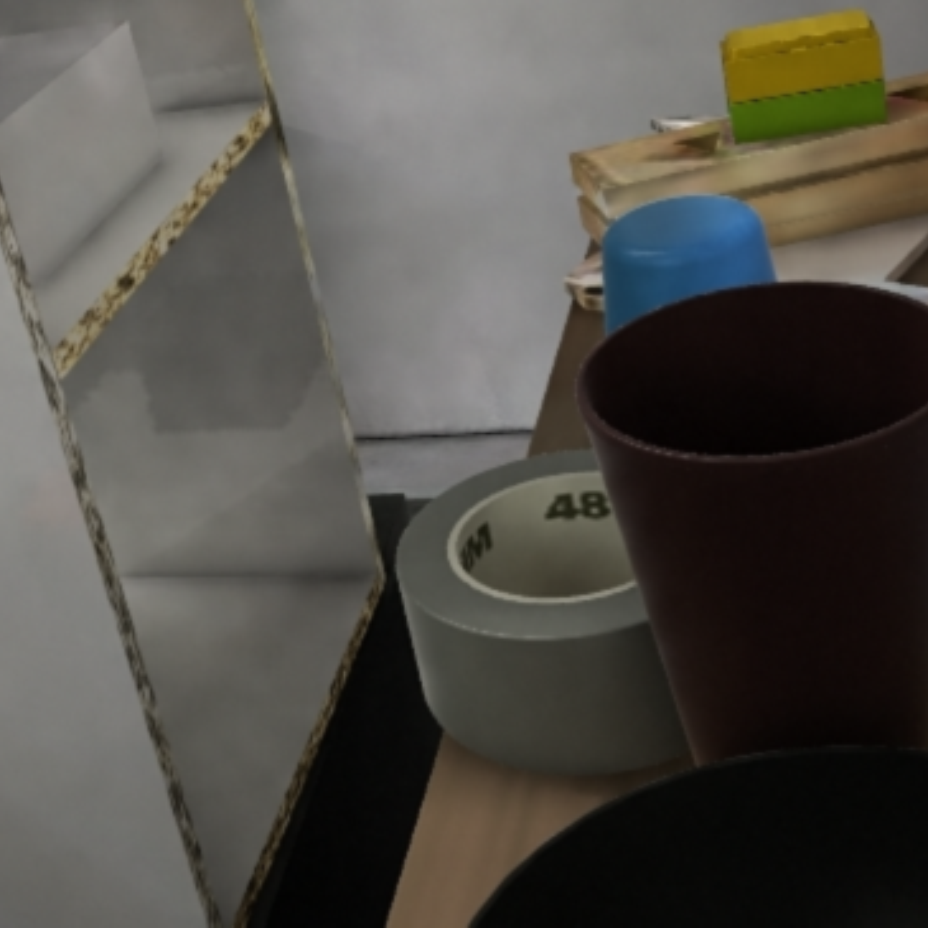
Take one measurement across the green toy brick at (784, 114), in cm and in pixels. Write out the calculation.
True span ≈ 6.5 cm
Edges: (729, 121), (884, 103)
Span in the image = √((884 − 729)² + (121 − 103)²) = 156 px
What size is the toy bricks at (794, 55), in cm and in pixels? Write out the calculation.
True span ≈ 6.5 cm
Edges: (722, 68), (879, 42)
Span in the image = √((879 − 722)² + (68 − 42)²) = 159 px
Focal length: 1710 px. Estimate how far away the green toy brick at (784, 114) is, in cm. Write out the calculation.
Depth = focal length × true span / span in the image = 1710 × 6.5 / 156 = 71.2 cm
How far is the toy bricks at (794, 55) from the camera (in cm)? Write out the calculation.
Depth = focal length × true span / span in the image = 1710 × 6.5 / 159 = 69.9 cm
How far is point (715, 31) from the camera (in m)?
1.823
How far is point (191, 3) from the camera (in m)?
0.884
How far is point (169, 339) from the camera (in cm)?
98.2
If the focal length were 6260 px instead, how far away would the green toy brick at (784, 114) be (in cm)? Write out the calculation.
Depth = focal length × true span / span in the image = 6260 × 6.5 / 156 = 260.8 cm
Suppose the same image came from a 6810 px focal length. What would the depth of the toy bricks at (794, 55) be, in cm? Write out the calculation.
Depth = focal length × true span / span in the image = 6810 × 6.5 / 159 = 278.4 cm
